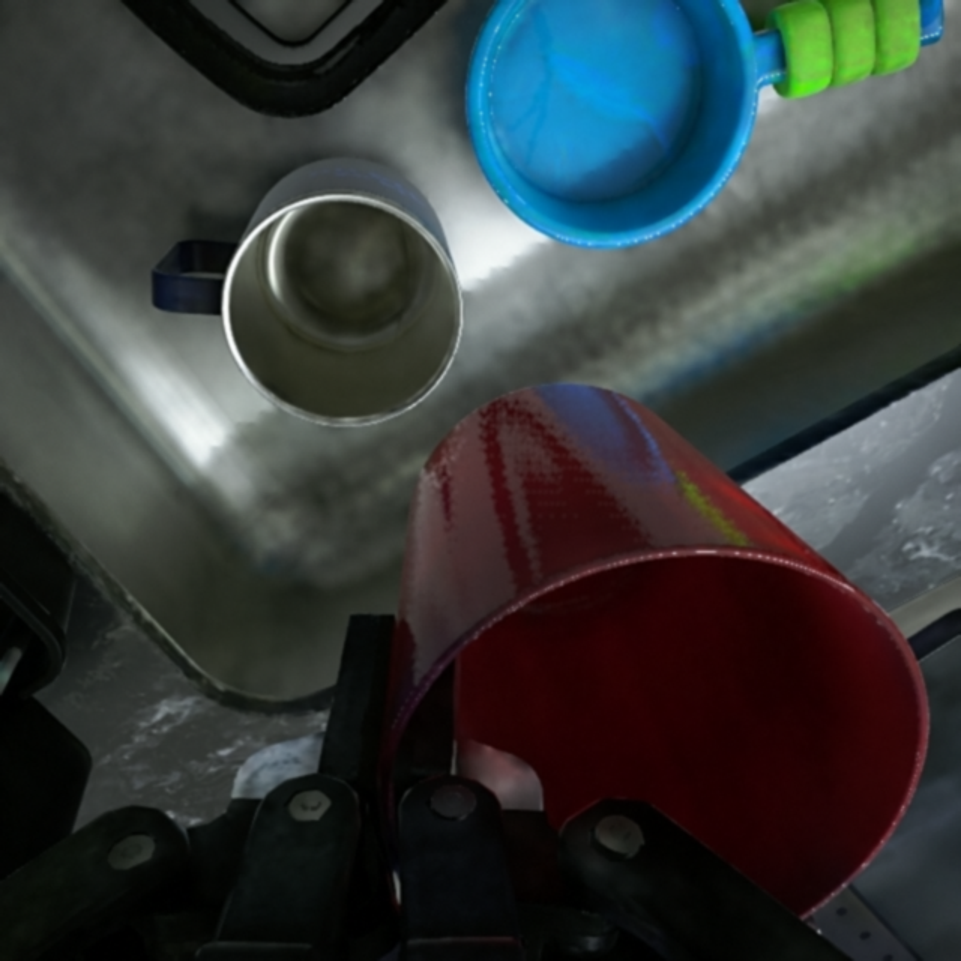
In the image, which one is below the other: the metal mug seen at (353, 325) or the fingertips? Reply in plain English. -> In the image, the fingertips are below the metal mug seen at (353, 325).
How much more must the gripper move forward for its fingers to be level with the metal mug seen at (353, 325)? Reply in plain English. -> Along the gripper's pointing direction, the metal mug seen at (353, 325) lies ahead of the fingertips by 0.317 m.
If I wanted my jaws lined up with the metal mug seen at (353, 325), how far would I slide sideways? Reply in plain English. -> To line the gripper up with the metal mug seen at (353, 325), it needs to move 0.046 m to the left.
